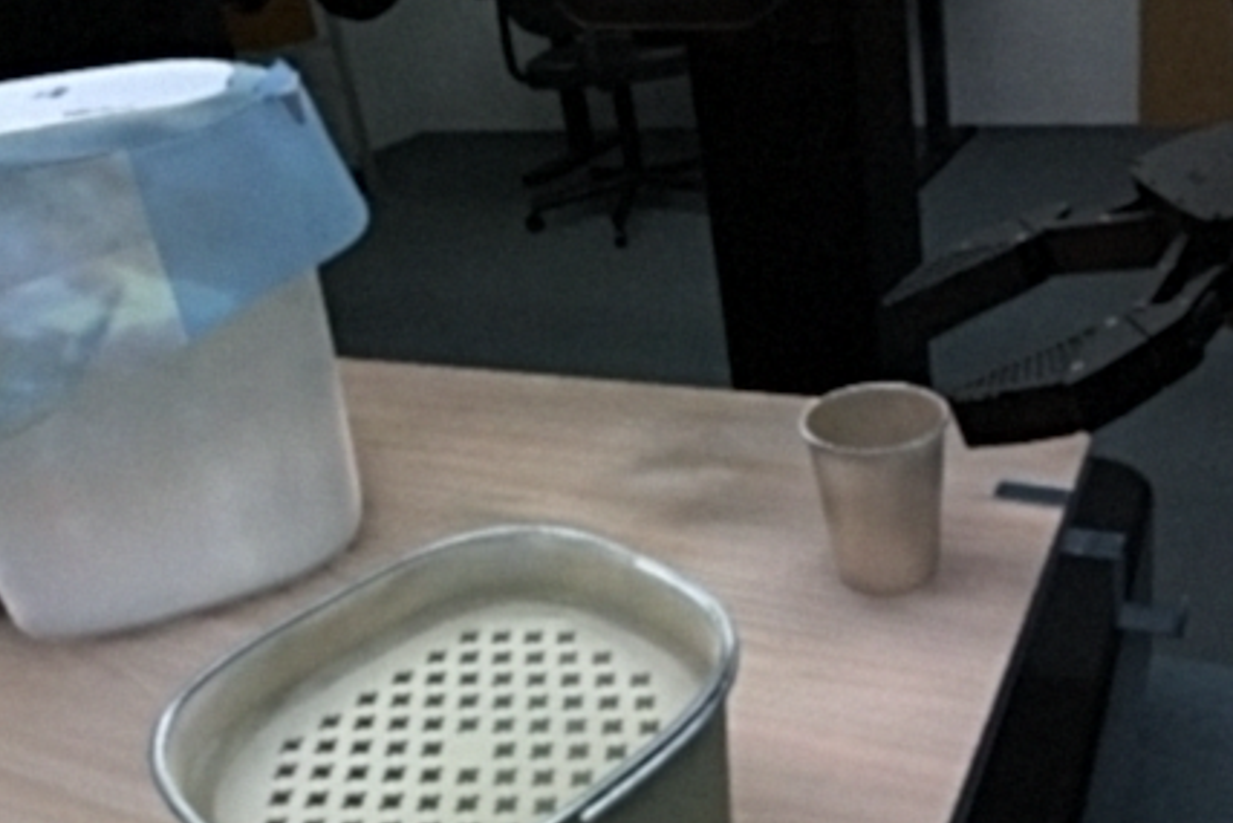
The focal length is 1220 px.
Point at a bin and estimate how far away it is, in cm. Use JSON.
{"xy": [111, 238], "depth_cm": 51.8}
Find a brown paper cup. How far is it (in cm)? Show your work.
Position in the image: (887, 515)
Edge pixels: (874, 384), (874, 597)
Span in the image = 597 - 384 = 213 px
Physical span ≈ 10.2 cm
Distance = focal length * physical span / span in the image = 1220 * 10.2 / 213 = 58.4 cm
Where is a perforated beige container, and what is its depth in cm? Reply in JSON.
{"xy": [434, 596], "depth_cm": 41.4}
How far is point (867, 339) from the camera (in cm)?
107.8
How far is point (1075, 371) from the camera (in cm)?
44.5
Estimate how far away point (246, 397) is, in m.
0.593
